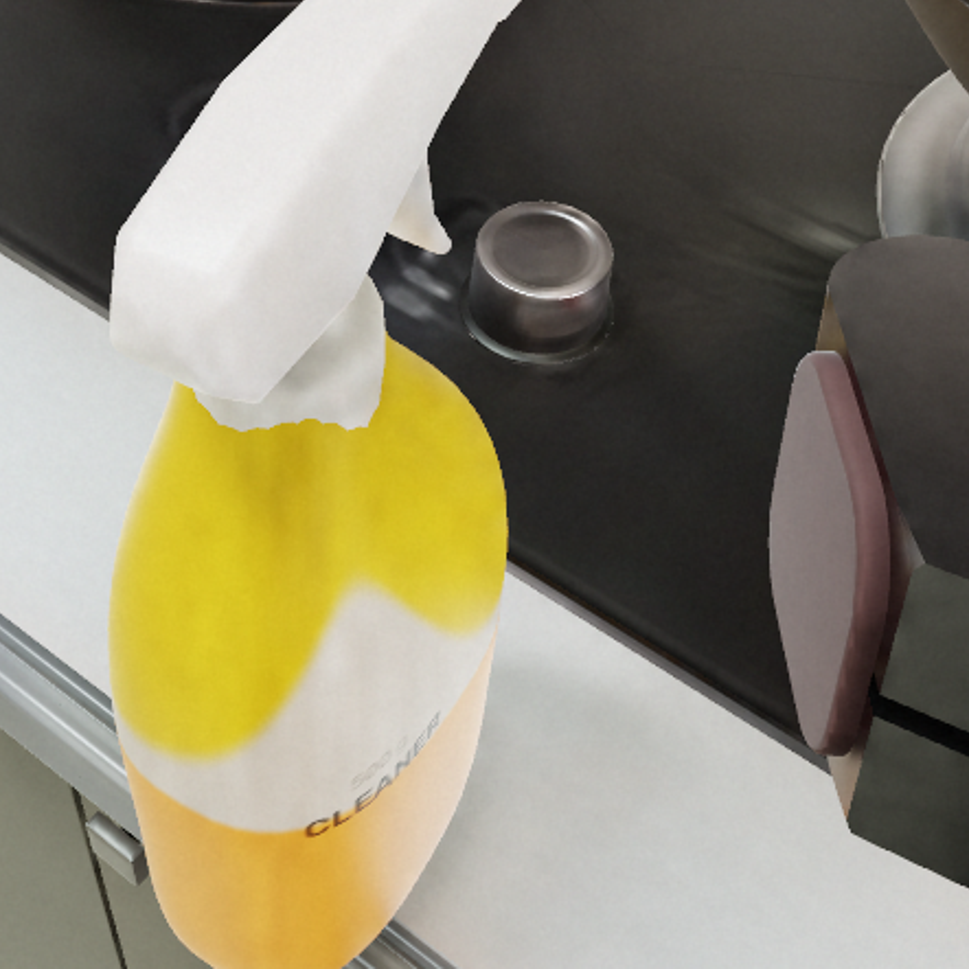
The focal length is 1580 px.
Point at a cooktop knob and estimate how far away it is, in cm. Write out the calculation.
Position in the image: (529, 308)
Opposite edges: (528, 352), (552, 201)
Size in pixels = √((552 − 528)² + (352 − 201)²) = 153 px
True size ≈ 4.7 cm
Distance from the camera = focal length × true size / size in pixels = 1580 × 4.7 / 153 = 48.5 cm
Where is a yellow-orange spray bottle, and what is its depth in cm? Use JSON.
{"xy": [268, 680], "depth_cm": 25.4}
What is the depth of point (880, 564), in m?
0.124
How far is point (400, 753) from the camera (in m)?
0.290
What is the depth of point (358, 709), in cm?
26.7
